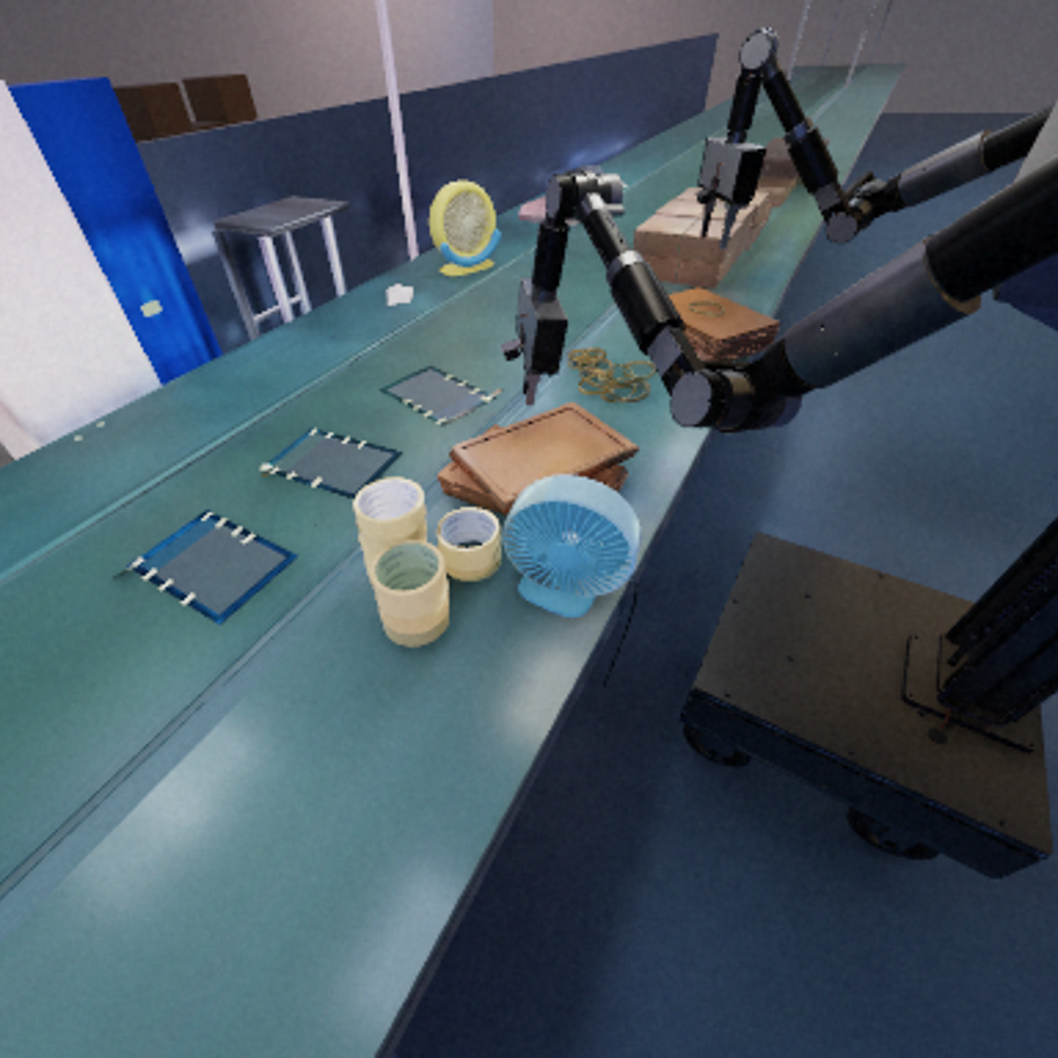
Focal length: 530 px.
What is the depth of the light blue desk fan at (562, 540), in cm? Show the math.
Real size ≈ 16.5 cm
Opposite edges: (507, 517), (633, 571)
Apparent size = √((633 - 507)² + (571 - 517)²) = 137 px
Depth = focal length × real size / apparent size = 530 × 16.5 / 137 = 63.8 cm
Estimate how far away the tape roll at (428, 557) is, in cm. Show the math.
Real size ≈ 8.1 cm
Opposite edges: (374, 588), (446, 570)
Apparent size = √((446 - 374)² + (588 - 570)²) = 74 px
Depth = focal length × real size / apparent size = 530 × 8.1 / 74 = 58.0 cm
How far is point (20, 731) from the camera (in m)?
0.608
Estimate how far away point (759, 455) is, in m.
2.122
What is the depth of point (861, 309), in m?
0.420
